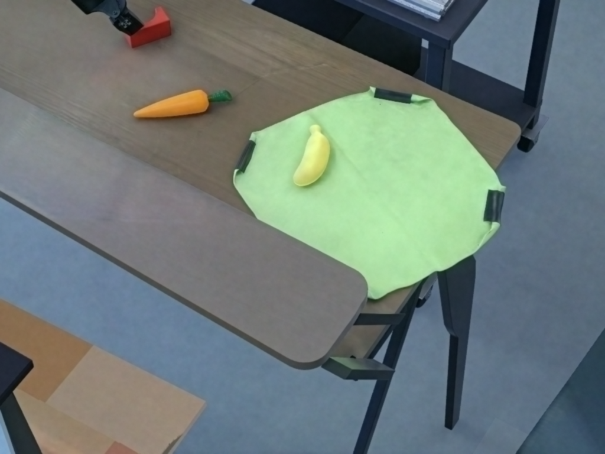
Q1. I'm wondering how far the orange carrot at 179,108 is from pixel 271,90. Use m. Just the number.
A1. 0.13

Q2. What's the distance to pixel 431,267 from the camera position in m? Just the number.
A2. 1.76

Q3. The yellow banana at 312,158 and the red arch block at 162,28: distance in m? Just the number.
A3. 0.31

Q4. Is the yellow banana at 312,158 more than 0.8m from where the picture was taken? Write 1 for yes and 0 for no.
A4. 1

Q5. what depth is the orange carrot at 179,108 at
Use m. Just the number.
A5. 1.90

